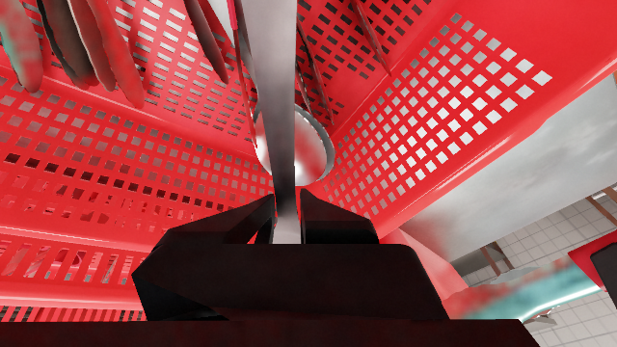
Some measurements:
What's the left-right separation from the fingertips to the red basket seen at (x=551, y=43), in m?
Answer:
Right 0.171 metres
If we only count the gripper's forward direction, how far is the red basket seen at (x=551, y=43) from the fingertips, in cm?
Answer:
~6.3 centimetres
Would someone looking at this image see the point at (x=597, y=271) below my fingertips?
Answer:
Yes
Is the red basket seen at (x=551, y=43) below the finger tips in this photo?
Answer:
No
